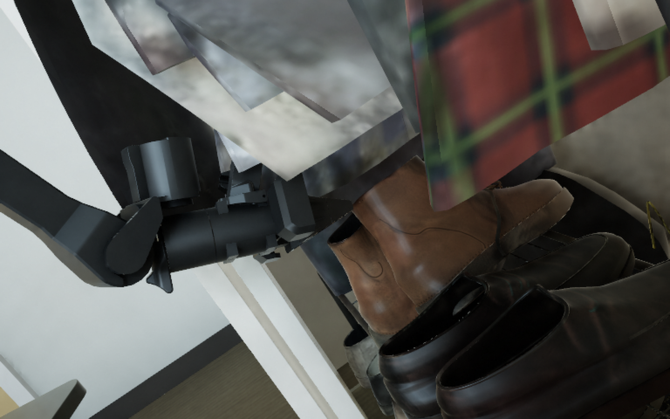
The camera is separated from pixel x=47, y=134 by 186.2 cm.
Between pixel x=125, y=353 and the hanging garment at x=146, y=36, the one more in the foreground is the hanging garment at x=146, y=36.
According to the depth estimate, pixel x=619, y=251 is 55.2 cm from the camera.
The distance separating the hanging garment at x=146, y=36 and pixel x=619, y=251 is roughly 50.9 cm.
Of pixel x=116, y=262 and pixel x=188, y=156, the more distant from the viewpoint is pixel x=188, y=156.
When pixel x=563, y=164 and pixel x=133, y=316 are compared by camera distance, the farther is pixel x=133, y=316.
